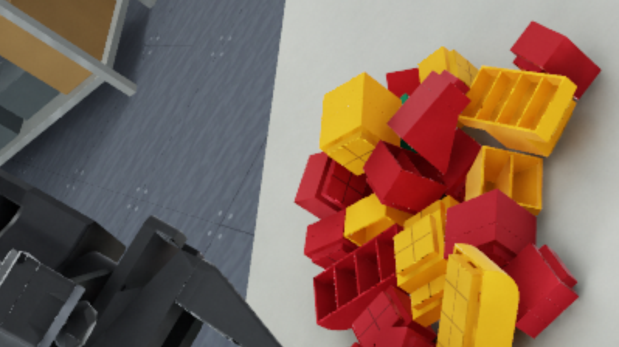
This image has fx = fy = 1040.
How far does the long yellow block at x=512, y=101 lie from the point of view of this shot?
520 millimetres
How far does the spot at pixel x=579, y=200 lie from the point of view of this shot?
494 millimetres
How far does the spot at pixel x=532, y=299 lie from the point of view of this shot?
462 millimetres
How far does the red block at x=532, y=264 lie from the point of view of this shot?
473 millimetres
How far does the spot at pixel x=492, y=50 lie from the point of view of this shot?
606 millimetres
